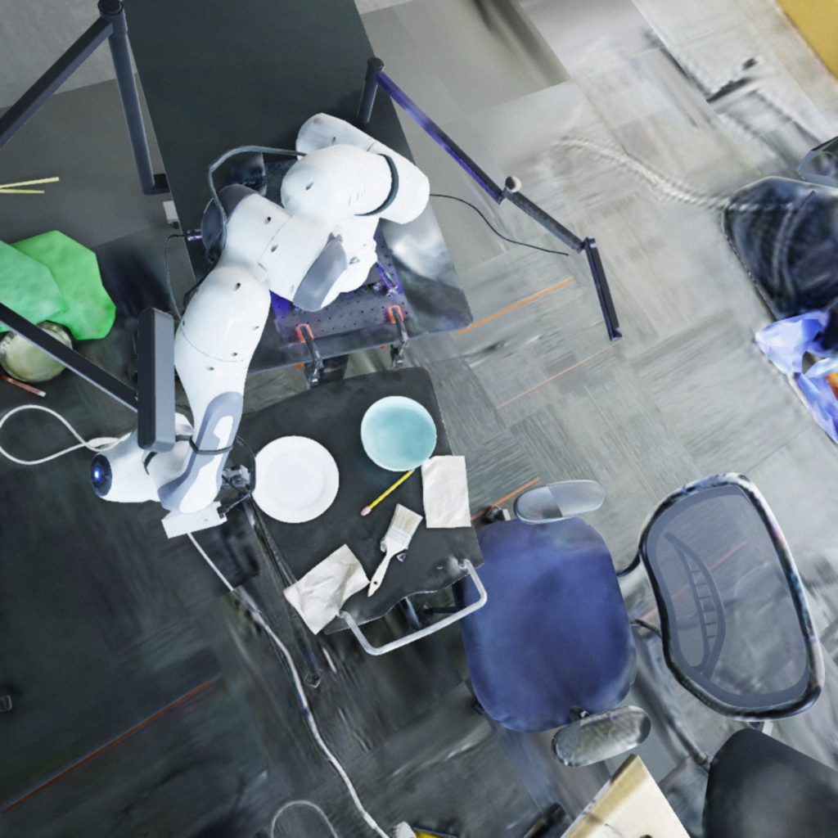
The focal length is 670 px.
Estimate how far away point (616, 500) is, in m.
2.42
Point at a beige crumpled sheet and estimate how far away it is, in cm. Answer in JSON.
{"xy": [314, 592], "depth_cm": 138.3}
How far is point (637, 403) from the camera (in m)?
2.57
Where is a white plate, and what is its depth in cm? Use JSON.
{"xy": [302, 488], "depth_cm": 144.7}
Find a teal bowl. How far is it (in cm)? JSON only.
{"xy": [388, 422], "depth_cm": 154.1}
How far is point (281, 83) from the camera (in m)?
1.68
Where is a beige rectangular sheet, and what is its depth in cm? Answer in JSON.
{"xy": [449, 494], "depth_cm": 152.2}
